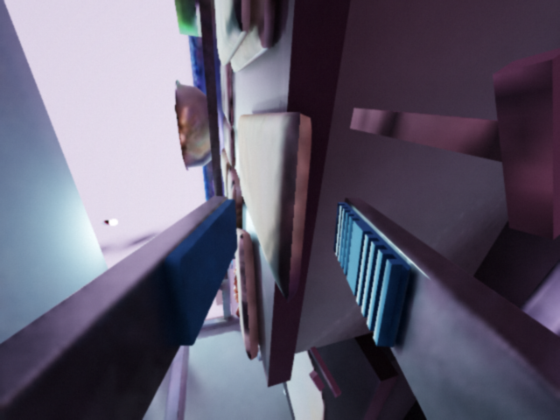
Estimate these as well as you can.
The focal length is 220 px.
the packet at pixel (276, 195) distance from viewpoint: 11 cm.
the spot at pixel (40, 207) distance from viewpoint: 111 cm.
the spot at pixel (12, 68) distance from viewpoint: 101 cm.
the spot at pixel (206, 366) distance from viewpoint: 115 cm.
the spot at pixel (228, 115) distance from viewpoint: 38 cm.
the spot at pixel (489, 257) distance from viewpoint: 31 cm.
